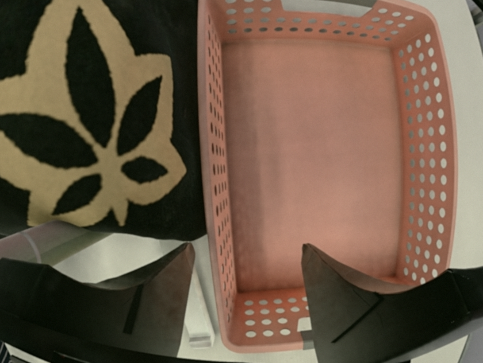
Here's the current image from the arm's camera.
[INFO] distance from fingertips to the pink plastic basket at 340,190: 15.3 centimeters
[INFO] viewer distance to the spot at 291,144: 25.2 centimeters
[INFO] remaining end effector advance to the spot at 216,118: 10.6 centimeters
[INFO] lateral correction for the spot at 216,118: left
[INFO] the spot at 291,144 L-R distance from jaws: 4.0 centimeters right
